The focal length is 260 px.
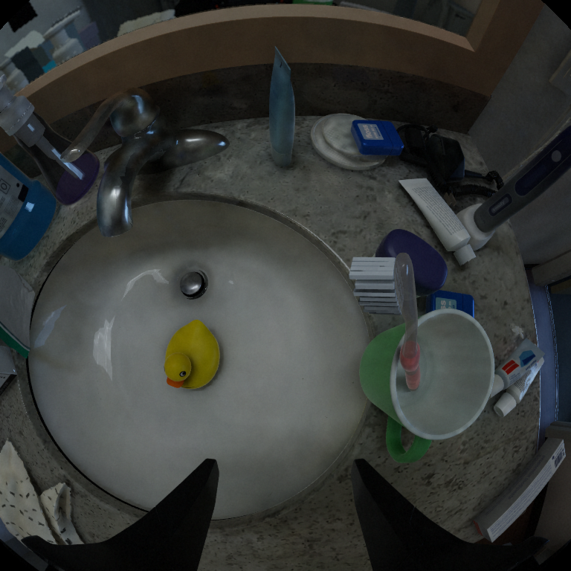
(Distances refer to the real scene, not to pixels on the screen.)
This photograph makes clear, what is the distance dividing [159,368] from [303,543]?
281 millimetres

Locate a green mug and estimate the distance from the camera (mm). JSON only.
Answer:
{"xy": [447, 367], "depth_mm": 172}

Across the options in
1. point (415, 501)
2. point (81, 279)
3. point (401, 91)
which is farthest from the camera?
point (81, 279)

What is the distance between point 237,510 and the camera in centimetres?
20.5

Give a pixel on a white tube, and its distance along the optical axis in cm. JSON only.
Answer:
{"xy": [419, 189], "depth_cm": 24.1}

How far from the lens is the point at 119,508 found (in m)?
0.168

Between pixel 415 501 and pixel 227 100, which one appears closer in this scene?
pixel 415 501

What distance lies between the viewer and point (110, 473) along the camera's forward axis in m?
0.220

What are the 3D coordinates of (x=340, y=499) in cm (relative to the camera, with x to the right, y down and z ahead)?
(4.8, 18.9, 17.5)

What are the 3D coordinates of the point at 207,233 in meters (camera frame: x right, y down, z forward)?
(-0.112, -0.075, 0.364)

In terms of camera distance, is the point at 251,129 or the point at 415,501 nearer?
the point at 415,501

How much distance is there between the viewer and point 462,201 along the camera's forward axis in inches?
9.95

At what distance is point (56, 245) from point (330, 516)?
0.420 meters

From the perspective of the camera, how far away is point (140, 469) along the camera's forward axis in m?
0.247

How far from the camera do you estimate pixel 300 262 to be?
1.063 ft

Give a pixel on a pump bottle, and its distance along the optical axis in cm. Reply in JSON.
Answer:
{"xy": [76, 185], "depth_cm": 23.2}

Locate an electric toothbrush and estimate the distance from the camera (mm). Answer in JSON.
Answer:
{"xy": [530, 184], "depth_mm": 137}

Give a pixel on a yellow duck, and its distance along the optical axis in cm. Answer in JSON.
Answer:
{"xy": [188, 364], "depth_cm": 28.0}

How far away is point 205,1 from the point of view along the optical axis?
131mm

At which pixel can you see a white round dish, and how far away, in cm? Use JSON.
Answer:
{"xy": [334, 137], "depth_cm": 25.2}

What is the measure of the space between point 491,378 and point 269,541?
9.16 inches

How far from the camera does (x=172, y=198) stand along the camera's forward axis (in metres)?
0.264

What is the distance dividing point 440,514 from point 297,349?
0.865 ft
